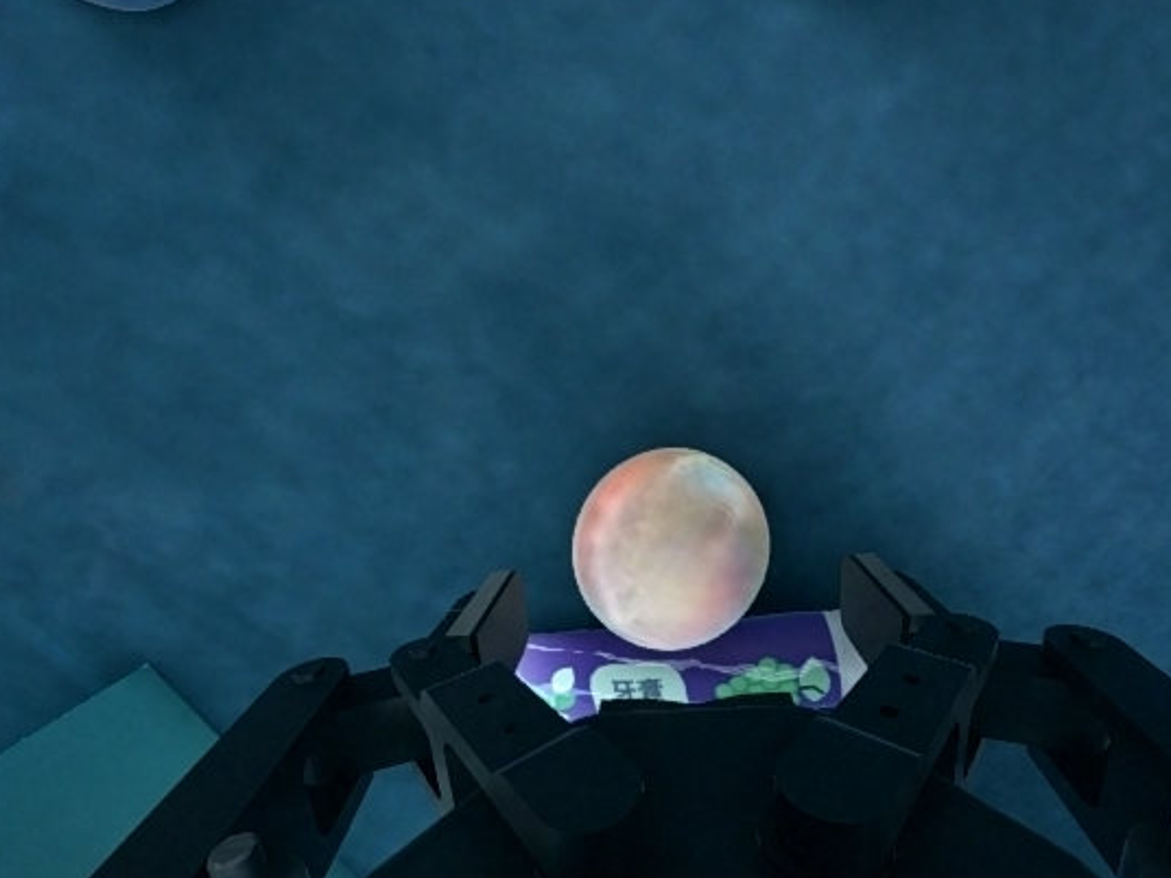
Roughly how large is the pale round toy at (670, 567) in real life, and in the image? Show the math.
Real span ~ 6.0 cm
Endpoints: (670, 447), (670, 650)
Span in pixels = 650 - 447 = 203 px
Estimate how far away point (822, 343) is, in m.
0.190
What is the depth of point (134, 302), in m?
0.187
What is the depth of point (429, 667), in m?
0.100
